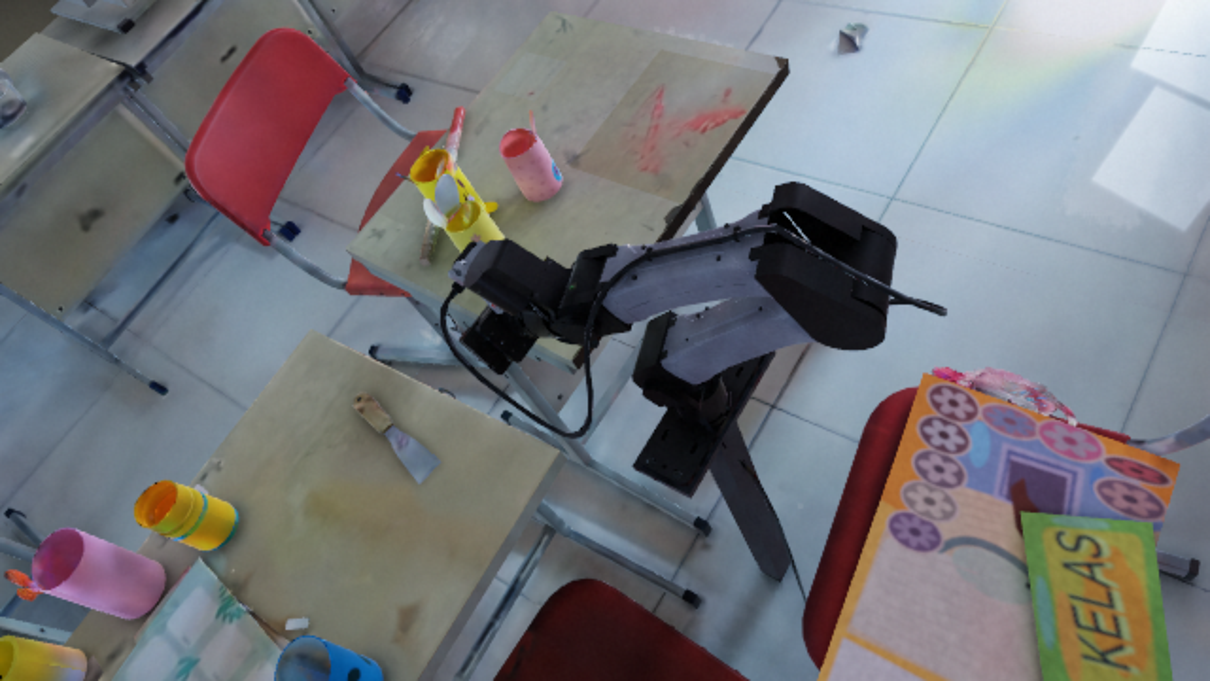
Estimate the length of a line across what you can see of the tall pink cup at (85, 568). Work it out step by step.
Actual span ≈ 8.6 cm
Edges: (79, 604), (92, 535)
Span in the image = √((92 - 79)² + (604 - 535)²) = 70 px
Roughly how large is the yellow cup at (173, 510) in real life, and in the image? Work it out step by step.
Actual span ≈ 12.6 cm
Edges: (140, 497), (234, 534)
Span in the image = √((234 - 140)² + (534 - 497)²) = 101 px
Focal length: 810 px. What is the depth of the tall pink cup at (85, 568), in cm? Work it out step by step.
Distance from the camera = focal length × actual span / span in the image = 810 × 8.6 / 70 = 99.5 cm
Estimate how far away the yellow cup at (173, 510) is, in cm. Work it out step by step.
Distance from the camera = focal length × actual span / span in the image = 810 × 12.6 / 101 = 101.0 cm
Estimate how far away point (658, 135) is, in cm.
125.6
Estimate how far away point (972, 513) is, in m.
1.10
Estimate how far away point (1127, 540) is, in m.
1.02
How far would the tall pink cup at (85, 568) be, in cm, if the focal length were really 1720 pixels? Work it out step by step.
Distance from the camera = focal length × actual span / span in the image = 1720 × 8.6 / 70 = 211.3 cm
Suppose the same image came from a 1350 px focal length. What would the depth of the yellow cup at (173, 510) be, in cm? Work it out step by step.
Distance from the camera = focal length × actual span / span in the image = 1350 × 12.6 / 101 = 168.4 cm
